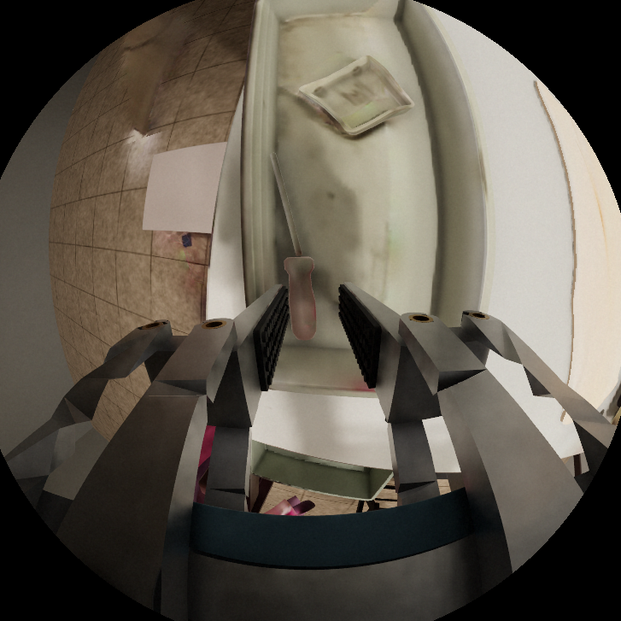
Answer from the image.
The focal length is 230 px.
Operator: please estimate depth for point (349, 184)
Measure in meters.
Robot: 0.131 meters
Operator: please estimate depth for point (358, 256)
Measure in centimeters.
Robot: 14.3 centimeters
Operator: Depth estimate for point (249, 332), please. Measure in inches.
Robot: 2.2 inches
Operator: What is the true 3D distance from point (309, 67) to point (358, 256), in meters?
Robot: 0.161 meters
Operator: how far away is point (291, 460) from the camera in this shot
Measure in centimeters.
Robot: 33.1 centimeters
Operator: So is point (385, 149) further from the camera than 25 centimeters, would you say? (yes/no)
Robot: no
